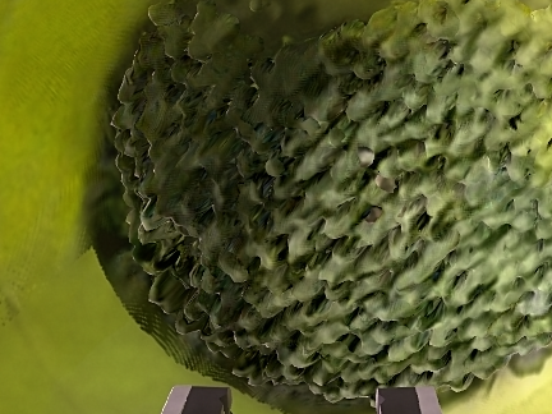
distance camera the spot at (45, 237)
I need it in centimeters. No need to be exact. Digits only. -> 29
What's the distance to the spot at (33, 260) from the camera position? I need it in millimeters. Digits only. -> 284
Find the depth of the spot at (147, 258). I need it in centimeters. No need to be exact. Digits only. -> 33
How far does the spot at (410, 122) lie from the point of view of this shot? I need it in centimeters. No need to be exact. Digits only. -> 29
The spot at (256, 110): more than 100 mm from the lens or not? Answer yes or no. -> Yes
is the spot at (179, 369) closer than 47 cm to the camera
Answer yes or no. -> Yes
